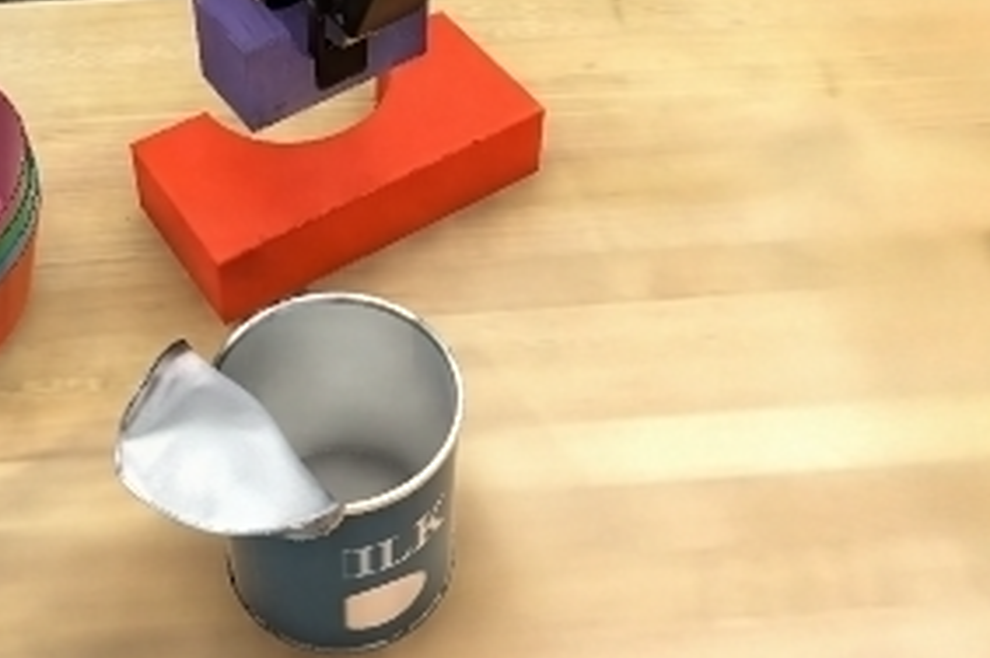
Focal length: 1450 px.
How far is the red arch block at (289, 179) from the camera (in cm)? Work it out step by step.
True size ≈ 15.5 cm
Opposite edges: (165, 241), (506, 73)
Size in the image = √((506 - 165)² + (241 - 73)²) = 380 px
Distance = focal length × true size / size in the image = 1450 × 15.5 / 380 = 59.1 cm
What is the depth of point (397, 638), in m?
0.460
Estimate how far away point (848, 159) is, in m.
0.612
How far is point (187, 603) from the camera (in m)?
0.473
